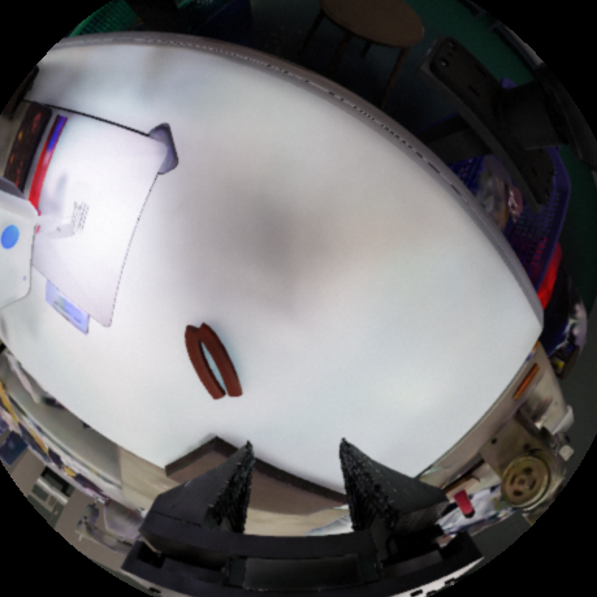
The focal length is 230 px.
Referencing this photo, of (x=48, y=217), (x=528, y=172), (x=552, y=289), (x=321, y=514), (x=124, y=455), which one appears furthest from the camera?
(x=552, y=289)

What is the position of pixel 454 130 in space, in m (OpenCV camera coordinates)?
(0.184, -0.190, 0.177)

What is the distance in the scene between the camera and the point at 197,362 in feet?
0.588

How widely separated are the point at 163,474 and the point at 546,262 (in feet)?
3.382

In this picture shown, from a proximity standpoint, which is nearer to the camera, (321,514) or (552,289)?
(321,514)

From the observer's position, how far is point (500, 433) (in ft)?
1.017

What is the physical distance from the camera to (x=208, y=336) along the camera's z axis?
0.172 metres

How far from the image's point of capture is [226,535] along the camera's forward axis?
0.040 m

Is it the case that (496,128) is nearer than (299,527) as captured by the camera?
Yes

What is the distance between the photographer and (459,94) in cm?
11.0

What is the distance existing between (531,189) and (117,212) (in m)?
0.405

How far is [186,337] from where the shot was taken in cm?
17.2

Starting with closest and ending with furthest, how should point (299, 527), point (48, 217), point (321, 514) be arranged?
point (48, 217), point (321, 514), point (299, 527)

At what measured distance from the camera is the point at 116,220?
143 millimetres

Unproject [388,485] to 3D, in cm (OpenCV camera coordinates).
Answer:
(3.4, 7.1, 6.4)

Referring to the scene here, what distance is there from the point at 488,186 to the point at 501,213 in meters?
0.106

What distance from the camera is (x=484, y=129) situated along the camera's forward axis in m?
0.124

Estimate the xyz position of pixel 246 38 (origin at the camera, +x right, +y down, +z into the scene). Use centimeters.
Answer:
(-17.8, -93.4, 44.1)

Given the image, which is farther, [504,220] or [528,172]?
[504,220]

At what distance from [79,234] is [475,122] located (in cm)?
38.0

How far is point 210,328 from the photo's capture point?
0.174 m

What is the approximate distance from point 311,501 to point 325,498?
2.3 cm

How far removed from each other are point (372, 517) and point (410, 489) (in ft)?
0.097
